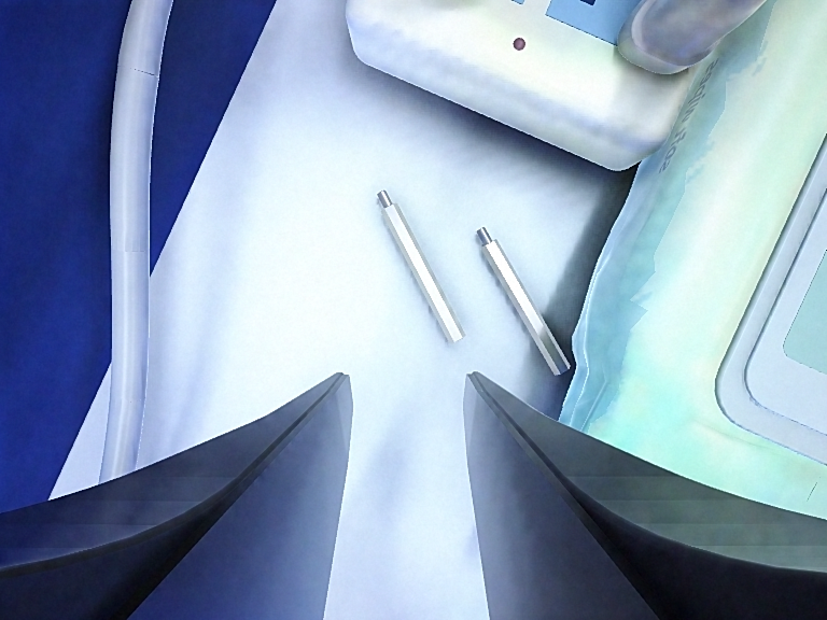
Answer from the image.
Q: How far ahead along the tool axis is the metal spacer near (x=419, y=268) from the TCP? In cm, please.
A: Still 5.4 cm.
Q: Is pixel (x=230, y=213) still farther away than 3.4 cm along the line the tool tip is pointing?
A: yep
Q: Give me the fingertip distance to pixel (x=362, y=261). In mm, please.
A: 63 mm away.
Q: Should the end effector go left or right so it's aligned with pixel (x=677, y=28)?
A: Pretty sure it's right.
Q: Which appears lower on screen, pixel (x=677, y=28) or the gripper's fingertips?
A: The gripper's fingertips are lower in the photo.
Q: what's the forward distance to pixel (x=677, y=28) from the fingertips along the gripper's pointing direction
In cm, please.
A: Estimated 6.0 cm.
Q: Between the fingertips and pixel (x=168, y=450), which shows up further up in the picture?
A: In the picture, the fingertips appear further up.
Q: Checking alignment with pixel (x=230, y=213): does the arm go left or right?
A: Left for pixel (x=230, y=213).
